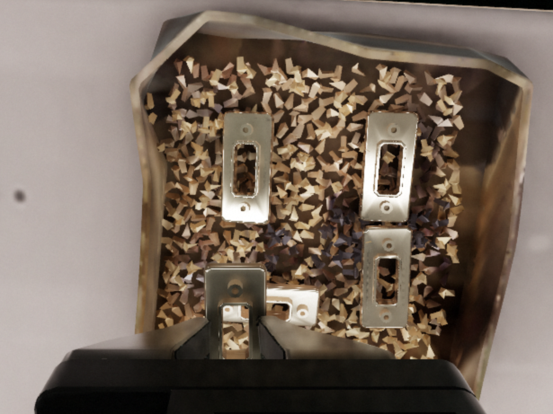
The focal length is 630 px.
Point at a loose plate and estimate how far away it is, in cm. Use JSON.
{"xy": [399, 201], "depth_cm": 22.0}
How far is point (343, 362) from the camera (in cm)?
10.3
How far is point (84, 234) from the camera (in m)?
0.244
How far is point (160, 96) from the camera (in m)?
0.225
